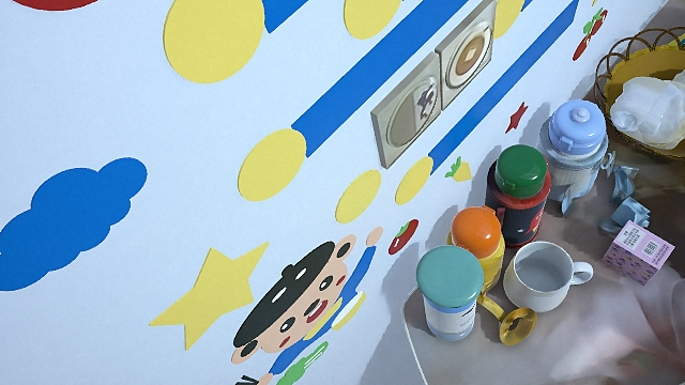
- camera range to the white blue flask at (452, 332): 81.5 centimetres
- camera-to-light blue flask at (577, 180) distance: 87.3 centimetres
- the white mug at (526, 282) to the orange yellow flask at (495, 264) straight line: 11.1 centimetres
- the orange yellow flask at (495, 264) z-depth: 80.2 centimetres
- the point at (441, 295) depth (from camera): 70.2 centimetres
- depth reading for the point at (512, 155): 77.5 centimetres
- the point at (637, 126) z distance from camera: 86.3 centimetres
